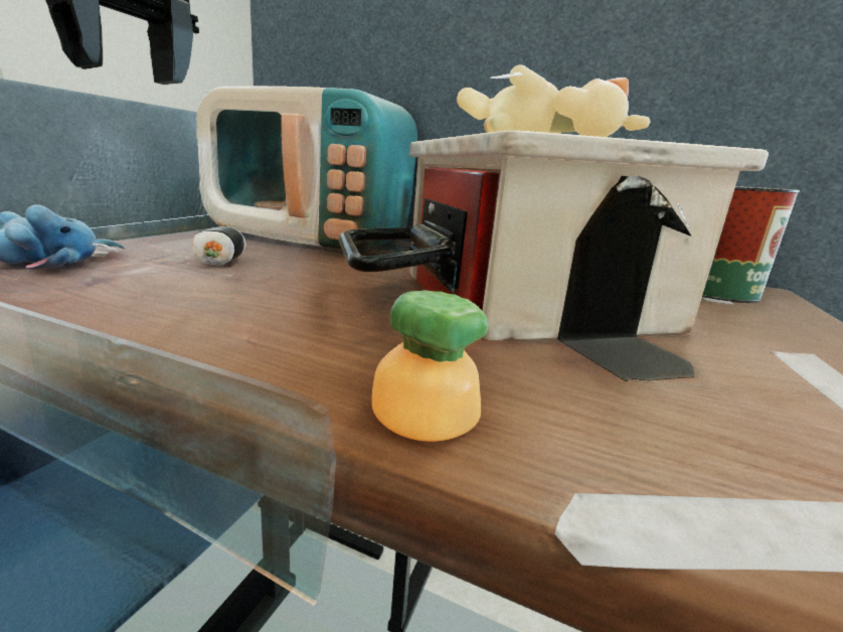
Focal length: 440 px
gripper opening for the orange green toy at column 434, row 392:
0.033 meters.
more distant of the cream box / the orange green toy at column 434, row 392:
The cream box.
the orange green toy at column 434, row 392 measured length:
0.049 meters.
